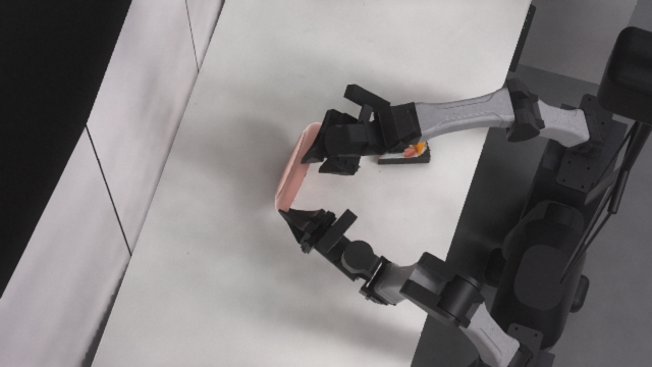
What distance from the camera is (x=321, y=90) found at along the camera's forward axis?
469.7 cm

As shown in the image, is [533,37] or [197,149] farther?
[533,37]

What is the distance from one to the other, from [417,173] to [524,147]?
84.7cm

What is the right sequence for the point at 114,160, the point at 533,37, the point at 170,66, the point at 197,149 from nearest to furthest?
1. the point at 114,160
2. the point at 170,66
3. the point at 197,149
4. the point at 533,37

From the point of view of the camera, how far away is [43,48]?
18.044 ft

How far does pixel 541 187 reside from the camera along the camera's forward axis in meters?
4.81

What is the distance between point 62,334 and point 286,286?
535mm

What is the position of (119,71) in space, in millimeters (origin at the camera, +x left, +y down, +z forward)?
(343, -185, 3833)

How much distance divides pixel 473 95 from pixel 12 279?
53.63 inches

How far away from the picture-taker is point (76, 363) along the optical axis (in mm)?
4531

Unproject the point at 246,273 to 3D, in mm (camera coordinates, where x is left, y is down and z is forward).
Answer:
(159, 180, 4600)

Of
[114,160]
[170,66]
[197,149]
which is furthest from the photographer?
[197,149]

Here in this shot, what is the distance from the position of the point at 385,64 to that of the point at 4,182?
1149 mm

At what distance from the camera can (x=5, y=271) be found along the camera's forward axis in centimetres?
536.2

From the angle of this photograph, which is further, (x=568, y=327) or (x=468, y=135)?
(x=568, y=327)

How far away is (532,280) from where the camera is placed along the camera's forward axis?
459.8cm

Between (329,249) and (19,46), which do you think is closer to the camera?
(329,249)

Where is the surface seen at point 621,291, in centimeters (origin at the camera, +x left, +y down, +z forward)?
(-68.8, 25.0, 536.5)

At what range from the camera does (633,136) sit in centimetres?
368.4

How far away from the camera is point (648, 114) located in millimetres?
3270

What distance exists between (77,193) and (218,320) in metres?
0.80

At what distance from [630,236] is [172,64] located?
4.867 feet

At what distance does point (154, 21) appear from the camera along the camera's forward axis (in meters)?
4.01
